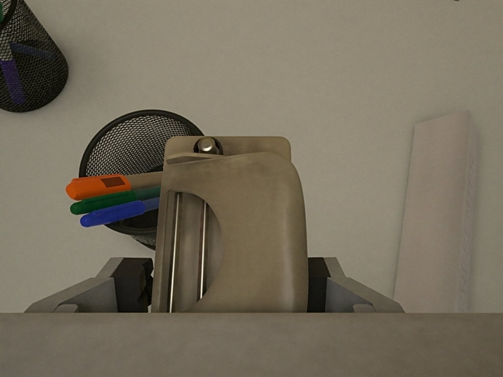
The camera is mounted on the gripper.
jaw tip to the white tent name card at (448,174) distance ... 253 millimeters.
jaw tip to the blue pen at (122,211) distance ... 122 millimeters.
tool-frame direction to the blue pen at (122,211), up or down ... Down.
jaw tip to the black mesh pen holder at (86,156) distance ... 157 millimeters.
